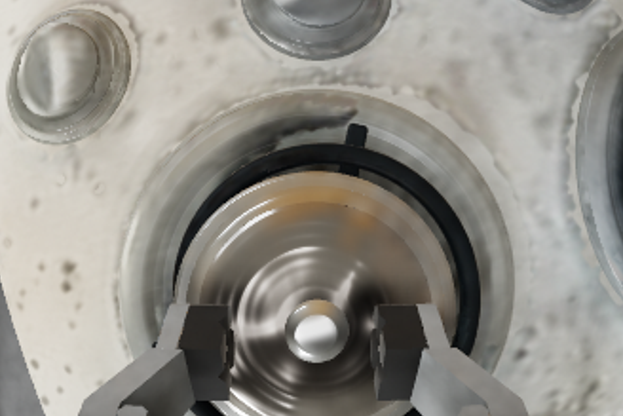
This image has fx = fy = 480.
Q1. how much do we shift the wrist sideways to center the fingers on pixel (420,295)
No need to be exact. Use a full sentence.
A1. The left/right displacement of pixel (420,295) relative to the tool tip is 0.03 meters right.

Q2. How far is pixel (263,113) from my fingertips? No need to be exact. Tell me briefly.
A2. Distance from the fingertips to pixel (263,113): 0.07 meters.

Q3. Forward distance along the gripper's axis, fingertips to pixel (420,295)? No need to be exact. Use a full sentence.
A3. Only counting the approach direction, pixel (420,295) is forward of the fingertip plane by 0.01 meters.

